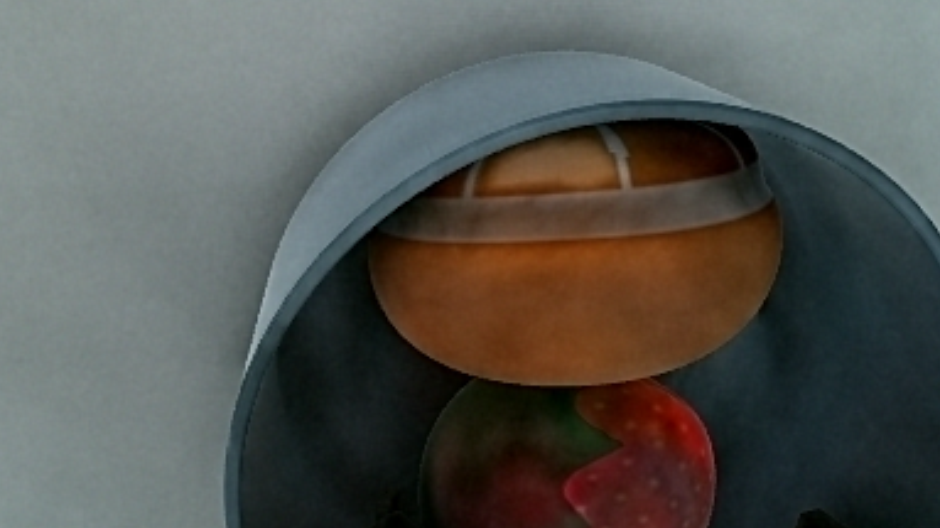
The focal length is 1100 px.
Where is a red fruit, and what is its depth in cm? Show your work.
Pixel: (514, 462)
Opposite edges: (419, 510), (711, 514)
Apparent size = sqrt((711 - 419)^2 + (514 - 510)^2) = 292 px
True size: about 4.8 cm
Depth = focal length * true size / apparent size = 1100 * 4.8 / 292 = 18.1 cm
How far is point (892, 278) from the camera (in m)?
0.167
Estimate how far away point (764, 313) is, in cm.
20.7
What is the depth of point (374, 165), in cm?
15.0
